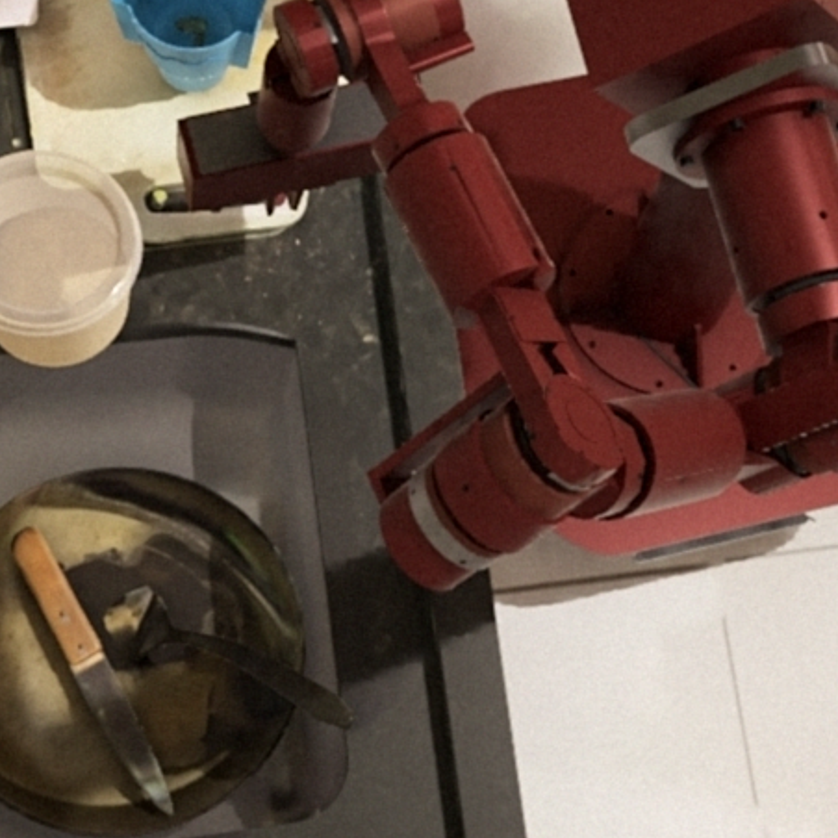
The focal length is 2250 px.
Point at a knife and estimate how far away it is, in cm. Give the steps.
Location: (82, 634)
Opposite edges: (21, 530), (164, 811)
Span in pixels = sqrt((164 - 21)^2 + (811 - 530)^2) = 315 px
Real span: about 24.1 cm
Depth = focal length * real span / span in pixels = 2250 * 24.1 / 315 = 172.1 cm
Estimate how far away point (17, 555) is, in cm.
171.0
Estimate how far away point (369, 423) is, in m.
1.655
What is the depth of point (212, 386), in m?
1.765
